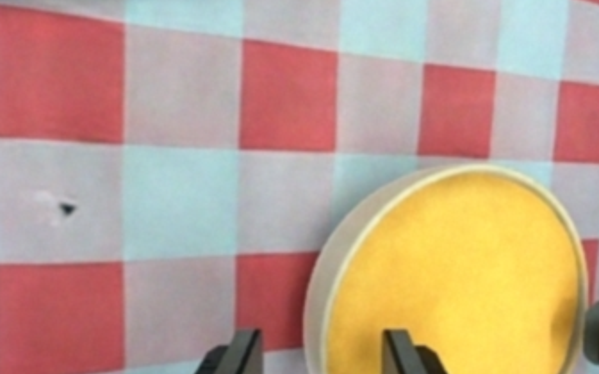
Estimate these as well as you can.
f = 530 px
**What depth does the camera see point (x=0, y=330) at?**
0.18m

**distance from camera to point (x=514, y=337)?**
0.20m

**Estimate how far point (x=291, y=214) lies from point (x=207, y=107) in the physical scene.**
0.05m

